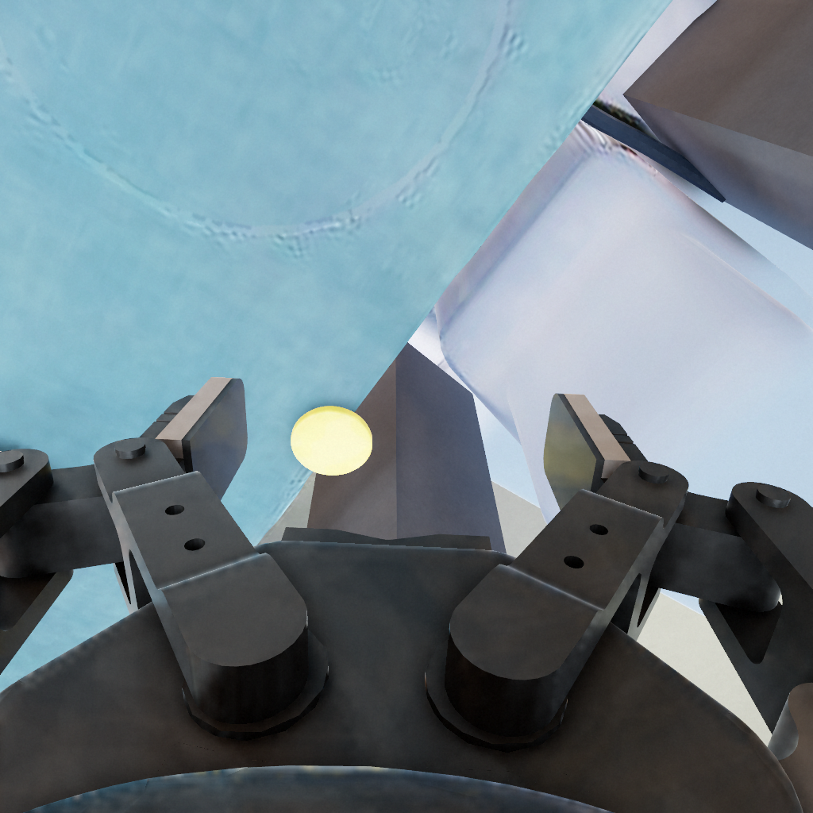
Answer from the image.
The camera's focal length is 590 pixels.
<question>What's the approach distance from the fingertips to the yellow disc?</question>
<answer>approx. 177 mm</answer>
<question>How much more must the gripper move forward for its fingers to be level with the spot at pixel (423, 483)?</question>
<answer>approx. 329 mm</answer>
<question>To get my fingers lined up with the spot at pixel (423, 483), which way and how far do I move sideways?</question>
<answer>13 mm right</answer>
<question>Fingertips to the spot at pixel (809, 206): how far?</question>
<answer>approx. 404 mm</answer>
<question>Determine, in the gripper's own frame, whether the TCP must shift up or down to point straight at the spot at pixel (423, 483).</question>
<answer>down</answer>
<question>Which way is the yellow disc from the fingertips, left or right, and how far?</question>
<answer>36 mm left</answer>
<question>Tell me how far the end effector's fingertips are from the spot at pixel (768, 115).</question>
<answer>approx. 394 mm</answer>
